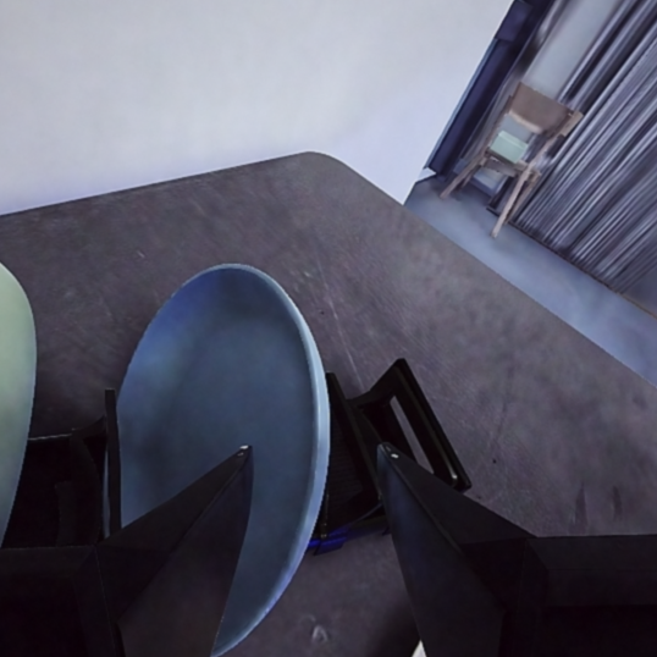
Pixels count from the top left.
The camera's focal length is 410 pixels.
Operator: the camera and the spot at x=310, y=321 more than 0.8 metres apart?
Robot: no
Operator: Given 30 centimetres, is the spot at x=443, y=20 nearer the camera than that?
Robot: no
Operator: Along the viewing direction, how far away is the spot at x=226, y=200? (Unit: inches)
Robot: 22.1 inches
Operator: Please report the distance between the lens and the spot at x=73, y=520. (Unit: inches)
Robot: 9.6 inches
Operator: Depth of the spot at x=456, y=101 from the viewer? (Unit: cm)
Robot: 118.4 centimetres
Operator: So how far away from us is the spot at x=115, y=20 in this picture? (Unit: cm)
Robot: 38.3 centimetres
